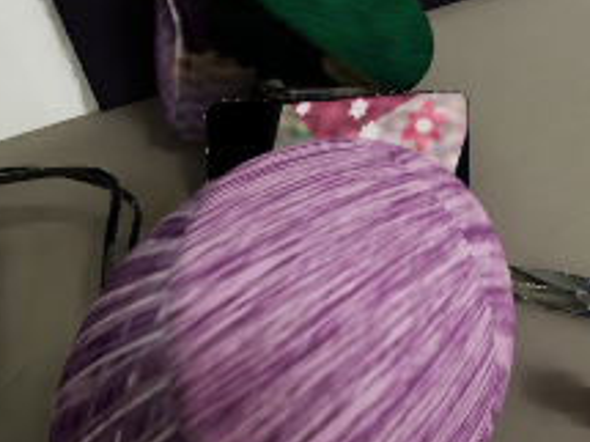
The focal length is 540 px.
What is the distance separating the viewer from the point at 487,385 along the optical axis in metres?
0.15

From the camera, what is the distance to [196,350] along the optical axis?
0.14m

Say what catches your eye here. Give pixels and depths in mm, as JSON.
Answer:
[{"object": "black power cable", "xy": [108, 251], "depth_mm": 260}, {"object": "purple yarn ball", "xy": [371, 369], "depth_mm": 133}, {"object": "dark green pouch", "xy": [349, 20], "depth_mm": 312}, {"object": "blue handled thread snips", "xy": [563, 295], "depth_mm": 261}]

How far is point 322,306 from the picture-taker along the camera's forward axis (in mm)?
138

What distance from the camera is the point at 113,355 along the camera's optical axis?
0.14 m

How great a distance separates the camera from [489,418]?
0.506ft

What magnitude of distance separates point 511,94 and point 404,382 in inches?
12.90

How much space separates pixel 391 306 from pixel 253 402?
0.04 metres

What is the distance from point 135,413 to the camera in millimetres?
134

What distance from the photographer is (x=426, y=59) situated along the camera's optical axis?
345 mm

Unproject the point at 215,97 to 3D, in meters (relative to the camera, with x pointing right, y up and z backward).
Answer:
(-0.054, 0.084, -0.370)

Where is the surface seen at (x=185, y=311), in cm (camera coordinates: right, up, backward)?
(-2.9, -2.4, -14.2)

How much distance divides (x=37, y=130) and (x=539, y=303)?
39.8 cm

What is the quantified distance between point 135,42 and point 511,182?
0.992 ft

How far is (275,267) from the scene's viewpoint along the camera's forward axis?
144mm
